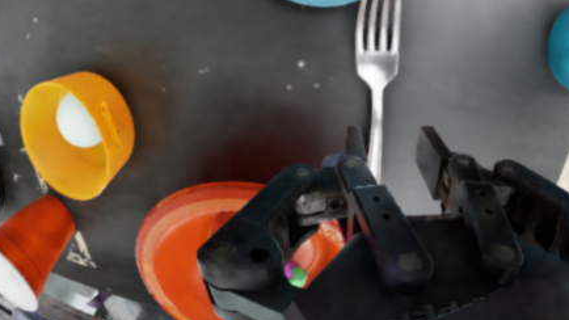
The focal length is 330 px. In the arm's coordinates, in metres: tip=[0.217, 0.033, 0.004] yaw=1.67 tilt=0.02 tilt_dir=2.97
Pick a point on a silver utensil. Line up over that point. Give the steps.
Silver utensil: pixel (369, 71)
Going straight down, the gripper lands at: (379, 121)
Error right in the image ≈ -0.007 m
Error up in the image ≈ 0.031 m
Image right, in the arm's axes = (cos(yaw), sin(yaw)) = (cos(1.67), sin(1.67)) = (-0.099, 0.995)
Image up, in the arm's axes = (-sin(yaw), cos(yaw)) = (-0.995, -0.099)
Move = error right × image right + error up × image up = -0.007 × (-0.099, 0.995) + 0.031 × (-0.995, -0.099) = (-0.030, -0.010) m
New position = tip + move = (0.217, 0.033) + (-0.030, -0.010) = (0.187, 0.023) m
Length of the move = √((-0.030)² + (-0.010)²) = 0.032 m
Lined up already (within 0.02 m)? 0.032 ≥ 0.02, so no
